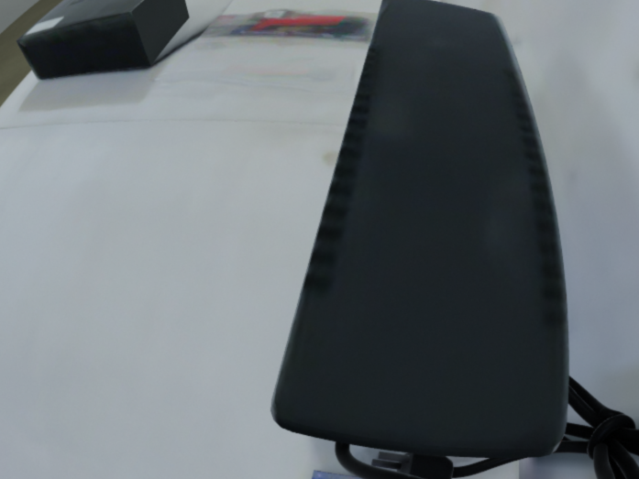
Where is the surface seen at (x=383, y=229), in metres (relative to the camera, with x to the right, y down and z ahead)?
(0.021, -0.003, 0.117)

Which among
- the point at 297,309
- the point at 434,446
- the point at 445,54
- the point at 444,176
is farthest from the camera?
the point at 445,54

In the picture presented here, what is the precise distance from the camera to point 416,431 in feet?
0.280

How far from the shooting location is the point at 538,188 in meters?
0.123

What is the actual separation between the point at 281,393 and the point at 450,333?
51 millimetres

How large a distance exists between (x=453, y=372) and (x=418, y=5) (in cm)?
23.2

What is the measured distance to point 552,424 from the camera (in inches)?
3.20

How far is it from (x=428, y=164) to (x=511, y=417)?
0.094 meters

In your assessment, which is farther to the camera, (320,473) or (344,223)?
(320,473)

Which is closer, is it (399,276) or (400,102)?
(399,276)

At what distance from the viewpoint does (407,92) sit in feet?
0.497

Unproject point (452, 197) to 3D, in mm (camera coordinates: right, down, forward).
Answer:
(48, -15, 122)

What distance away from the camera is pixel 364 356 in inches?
3.81

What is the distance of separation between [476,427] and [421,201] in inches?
3.05

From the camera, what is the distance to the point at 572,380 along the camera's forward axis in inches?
6.76

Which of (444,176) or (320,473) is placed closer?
(444,176)

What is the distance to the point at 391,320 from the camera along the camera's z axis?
10.2 centimetres

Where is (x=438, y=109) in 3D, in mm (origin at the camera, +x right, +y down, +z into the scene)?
(54, -58, 146)

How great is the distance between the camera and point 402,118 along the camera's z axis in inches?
5.62

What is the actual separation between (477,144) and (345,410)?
0.374ft

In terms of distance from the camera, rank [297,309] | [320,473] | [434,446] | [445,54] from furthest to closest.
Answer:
[320,473] → [445,54] → [297,309] → [434,446]

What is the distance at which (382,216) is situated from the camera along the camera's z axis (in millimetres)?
119

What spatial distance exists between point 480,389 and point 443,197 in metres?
0.068
